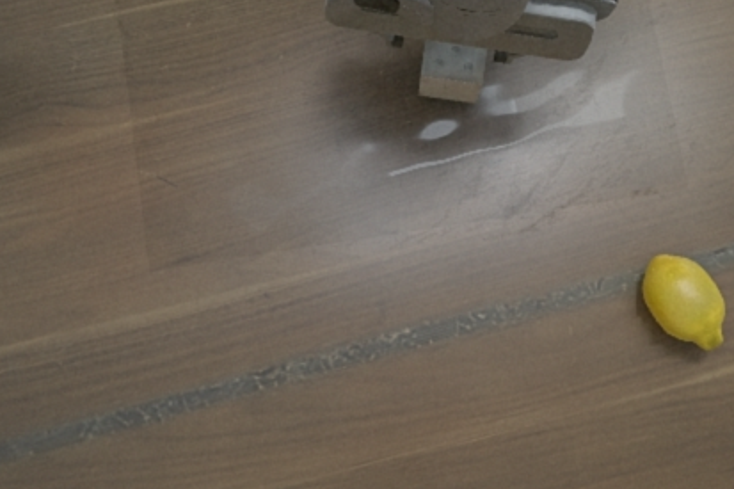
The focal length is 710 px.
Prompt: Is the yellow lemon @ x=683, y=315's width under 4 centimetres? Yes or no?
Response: No.

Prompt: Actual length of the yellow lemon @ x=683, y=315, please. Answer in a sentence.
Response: I'd guess 8.7 centimetres.

